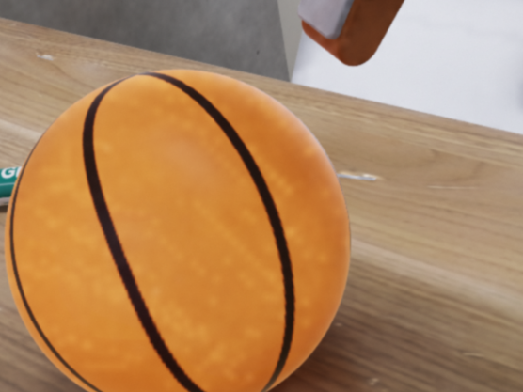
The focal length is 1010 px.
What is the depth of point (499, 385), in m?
0.339
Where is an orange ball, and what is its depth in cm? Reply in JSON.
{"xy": [143, 302], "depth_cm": 28.8}
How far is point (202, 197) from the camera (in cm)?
28.9
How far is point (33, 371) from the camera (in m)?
0.391
